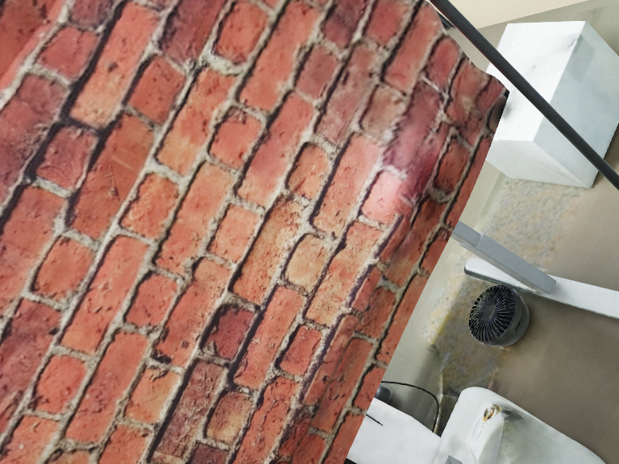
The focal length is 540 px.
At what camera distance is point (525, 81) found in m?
1.003

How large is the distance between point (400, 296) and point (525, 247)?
102.1cm

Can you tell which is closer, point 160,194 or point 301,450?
point 160,194

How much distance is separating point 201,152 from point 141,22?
0.677 feet

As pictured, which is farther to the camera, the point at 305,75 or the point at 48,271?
the point at 305,75

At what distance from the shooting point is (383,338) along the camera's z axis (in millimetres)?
1017

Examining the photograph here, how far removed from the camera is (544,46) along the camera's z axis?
173.9 cm

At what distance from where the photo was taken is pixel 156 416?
86.3cm

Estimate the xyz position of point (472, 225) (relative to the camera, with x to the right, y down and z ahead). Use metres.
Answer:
(0.644, -0.027, 2.116)

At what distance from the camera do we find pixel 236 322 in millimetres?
902

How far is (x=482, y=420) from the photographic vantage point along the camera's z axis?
146.8 centimetres

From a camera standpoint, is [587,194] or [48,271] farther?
[587,194]

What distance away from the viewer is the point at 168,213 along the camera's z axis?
2.715ft

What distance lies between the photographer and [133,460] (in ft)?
2.794

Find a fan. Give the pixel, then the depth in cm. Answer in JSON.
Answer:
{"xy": [492, 316], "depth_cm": 173.0}

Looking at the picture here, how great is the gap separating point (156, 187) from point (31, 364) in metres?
0.306

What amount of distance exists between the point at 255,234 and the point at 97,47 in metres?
0.367

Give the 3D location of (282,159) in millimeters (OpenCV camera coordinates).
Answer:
(-46, -122, 907)
